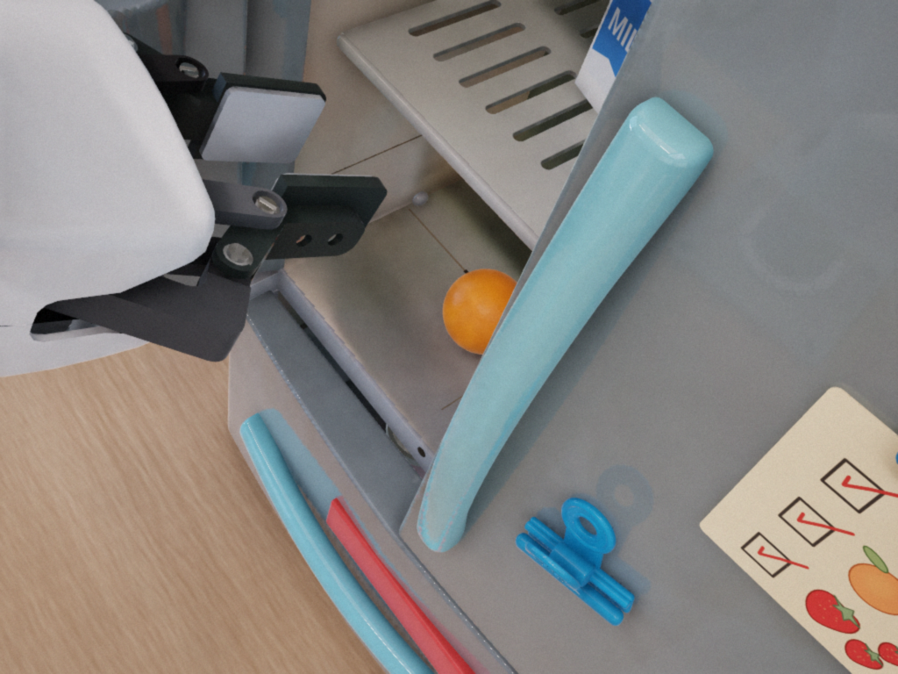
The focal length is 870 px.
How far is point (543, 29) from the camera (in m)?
0.431
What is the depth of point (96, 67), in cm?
22.4
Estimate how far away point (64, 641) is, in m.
0.585
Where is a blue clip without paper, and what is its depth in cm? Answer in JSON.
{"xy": [567, 555], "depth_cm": 32.1}
